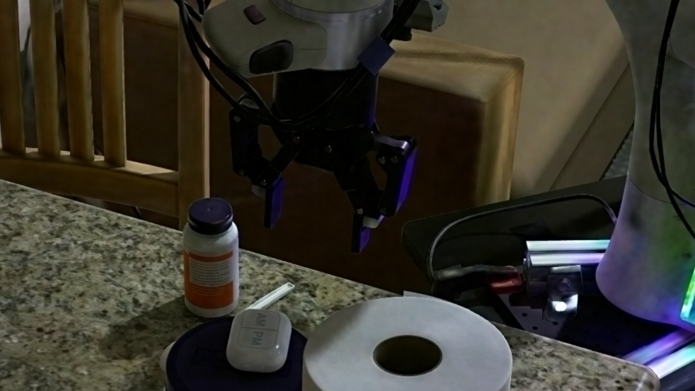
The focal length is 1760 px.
Operator: Ignore everything else; how wide is the white pill box, in meters? Just the number.
Robot: 0.04
Operator: Depth to the bottle at (211,273), please. (in meters) Just the number.
Robot: 1.59
